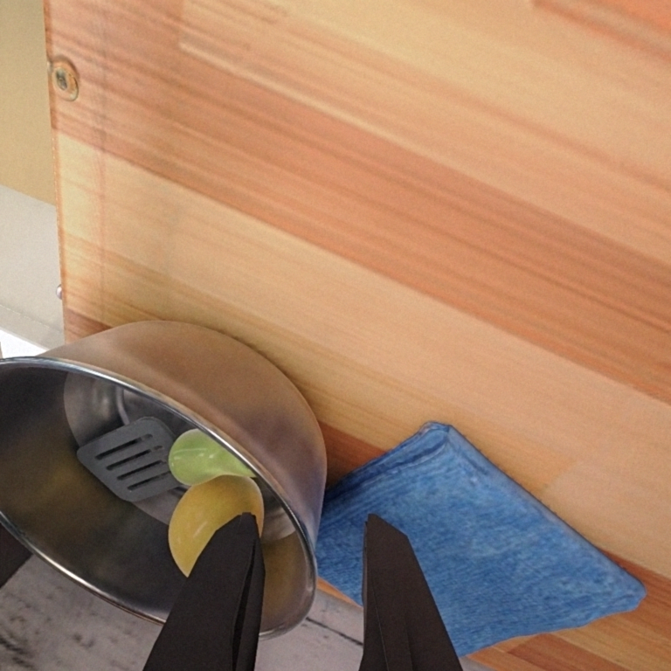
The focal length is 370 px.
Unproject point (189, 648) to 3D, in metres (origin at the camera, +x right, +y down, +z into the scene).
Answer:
(-0.029, 0.062, 0.074)

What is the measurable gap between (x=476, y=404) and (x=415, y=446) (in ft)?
0.082

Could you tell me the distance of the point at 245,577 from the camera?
0.284 ft

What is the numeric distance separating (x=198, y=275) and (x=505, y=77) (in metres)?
0.093

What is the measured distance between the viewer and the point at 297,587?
120 mm

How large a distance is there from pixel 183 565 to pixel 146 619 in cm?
3.7

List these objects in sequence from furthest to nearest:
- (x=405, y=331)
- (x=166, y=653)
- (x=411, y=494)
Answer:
1. (x=411, y=494)
2. (x=405, y=331)
3. (x=166, y=653)

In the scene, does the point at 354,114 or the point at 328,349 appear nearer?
the point at 354,114

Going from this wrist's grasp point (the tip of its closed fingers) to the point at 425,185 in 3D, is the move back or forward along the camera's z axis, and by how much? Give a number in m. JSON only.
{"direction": "back", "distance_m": 0.017}

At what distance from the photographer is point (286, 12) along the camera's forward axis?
0.078 meters

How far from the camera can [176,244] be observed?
0.111 m

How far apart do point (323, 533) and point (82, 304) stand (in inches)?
4.98

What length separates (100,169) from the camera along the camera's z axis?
10.5 centimetres

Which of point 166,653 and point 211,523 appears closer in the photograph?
point 166,653

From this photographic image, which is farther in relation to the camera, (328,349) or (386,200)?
(328,349)

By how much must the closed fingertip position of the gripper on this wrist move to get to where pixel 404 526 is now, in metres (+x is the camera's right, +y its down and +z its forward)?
(0.032, 0.011, 0.032)

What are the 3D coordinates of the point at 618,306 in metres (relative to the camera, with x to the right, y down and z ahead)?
(0.069, -0.007, 0.091)

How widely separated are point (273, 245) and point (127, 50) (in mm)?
56

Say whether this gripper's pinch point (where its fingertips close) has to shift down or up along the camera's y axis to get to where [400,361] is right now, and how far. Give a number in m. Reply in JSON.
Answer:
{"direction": "up", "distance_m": 0.051}

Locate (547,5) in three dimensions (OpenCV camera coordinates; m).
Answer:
(0.039, -0.061, 0.069)

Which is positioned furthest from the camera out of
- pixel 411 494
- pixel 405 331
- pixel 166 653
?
pixel 411 494

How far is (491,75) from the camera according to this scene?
75mm

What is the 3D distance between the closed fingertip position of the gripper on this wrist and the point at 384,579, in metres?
0.027

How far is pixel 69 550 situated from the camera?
140 millimetres

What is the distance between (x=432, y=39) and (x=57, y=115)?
9.8 cm

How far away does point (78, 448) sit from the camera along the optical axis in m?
0.146

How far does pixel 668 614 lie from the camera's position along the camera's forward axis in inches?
5.48
